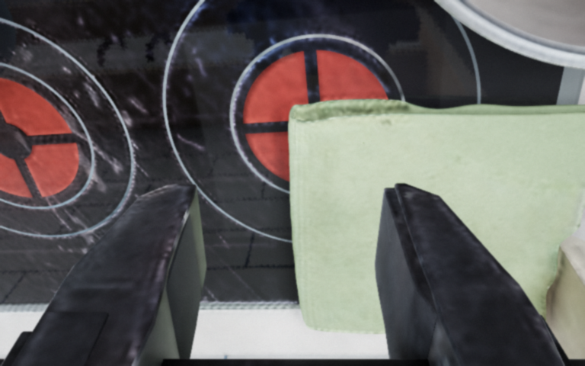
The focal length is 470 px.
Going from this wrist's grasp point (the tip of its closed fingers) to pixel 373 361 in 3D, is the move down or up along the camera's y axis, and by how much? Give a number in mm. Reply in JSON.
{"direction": "down", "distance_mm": 17}

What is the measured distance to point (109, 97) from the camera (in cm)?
16.0

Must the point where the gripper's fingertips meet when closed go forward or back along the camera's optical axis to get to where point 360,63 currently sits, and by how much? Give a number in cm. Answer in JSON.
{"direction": "forward", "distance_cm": 4.5}

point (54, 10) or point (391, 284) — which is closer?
point (391, 284)

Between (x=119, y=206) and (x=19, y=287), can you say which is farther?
(x=19, y=287)

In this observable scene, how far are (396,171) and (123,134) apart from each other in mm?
98

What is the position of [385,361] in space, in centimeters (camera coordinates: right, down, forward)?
(1.4, 2.6, 6.8)

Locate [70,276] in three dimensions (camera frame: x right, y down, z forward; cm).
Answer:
(-3.4, 1.4, 7.1)

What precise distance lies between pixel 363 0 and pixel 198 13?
0.050 m

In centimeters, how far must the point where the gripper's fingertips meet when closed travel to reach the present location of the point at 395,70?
7.2

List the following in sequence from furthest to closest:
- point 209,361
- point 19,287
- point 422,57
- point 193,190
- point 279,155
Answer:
1. point 19,287
2. point 279,155
3. point 422,57
4. point 193,190
5. point 209,361

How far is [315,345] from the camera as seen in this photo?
229 mm

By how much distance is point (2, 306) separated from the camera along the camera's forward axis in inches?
8.83

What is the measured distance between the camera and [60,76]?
0.517 feet

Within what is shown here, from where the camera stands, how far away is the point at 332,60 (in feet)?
0.483

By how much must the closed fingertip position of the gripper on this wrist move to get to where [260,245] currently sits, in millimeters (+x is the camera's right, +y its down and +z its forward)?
(-12, 16, 89)

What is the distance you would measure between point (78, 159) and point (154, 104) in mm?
41

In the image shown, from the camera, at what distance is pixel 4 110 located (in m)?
0.166

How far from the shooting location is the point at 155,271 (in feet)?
0.237

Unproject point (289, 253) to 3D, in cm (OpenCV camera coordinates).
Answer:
(-0.1, 2.9, 19.3)

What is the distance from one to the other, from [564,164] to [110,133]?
6.14 inches

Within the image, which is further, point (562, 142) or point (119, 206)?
point (119, 206)

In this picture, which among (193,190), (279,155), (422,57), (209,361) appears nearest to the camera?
(209,361)

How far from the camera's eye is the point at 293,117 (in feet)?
0.504

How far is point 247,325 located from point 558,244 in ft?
0.456

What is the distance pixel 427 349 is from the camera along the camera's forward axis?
68mm

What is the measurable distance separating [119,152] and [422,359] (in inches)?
5.43
